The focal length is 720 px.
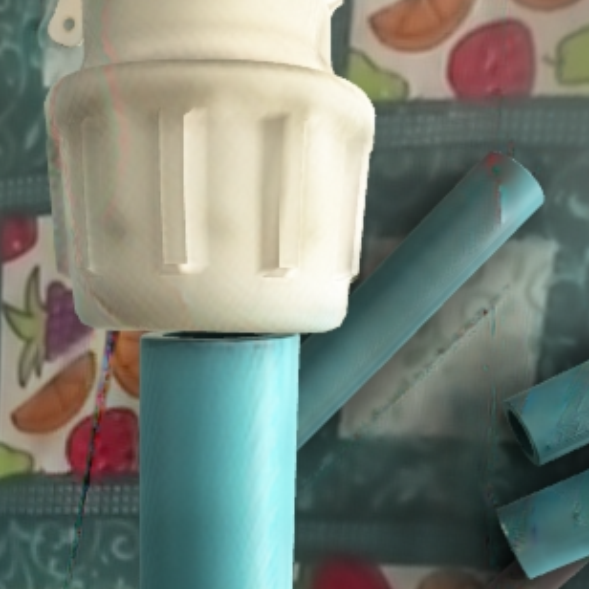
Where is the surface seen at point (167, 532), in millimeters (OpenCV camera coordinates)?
(-16, 29, 85)

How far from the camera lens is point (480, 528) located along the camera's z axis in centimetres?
22.1

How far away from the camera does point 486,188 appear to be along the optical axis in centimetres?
20.8

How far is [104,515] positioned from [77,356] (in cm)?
5.3

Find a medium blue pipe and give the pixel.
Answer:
(350, 362)

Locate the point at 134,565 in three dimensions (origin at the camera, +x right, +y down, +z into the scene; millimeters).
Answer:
(-52, 88, 222)

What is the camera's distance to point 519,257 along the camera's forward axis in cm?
22.8

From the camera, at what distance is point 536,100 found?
23.1cm

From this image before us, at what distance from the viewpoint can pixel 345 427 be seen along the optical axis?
0.736 feet

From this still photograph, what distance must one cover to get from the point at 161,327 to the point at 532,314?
169 mm

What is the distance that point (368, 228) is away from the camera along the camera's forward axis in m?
0.229

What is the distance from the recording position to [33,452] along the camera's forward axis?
0.739ft

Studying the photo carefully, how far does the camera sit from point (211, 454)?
0.275ft

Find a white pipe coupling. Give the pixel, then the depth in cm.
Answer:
(215,62), 7.7 cm

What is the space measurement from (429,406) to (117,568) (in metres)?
0.113

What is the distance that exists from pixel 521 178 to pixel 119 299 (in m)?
0.153
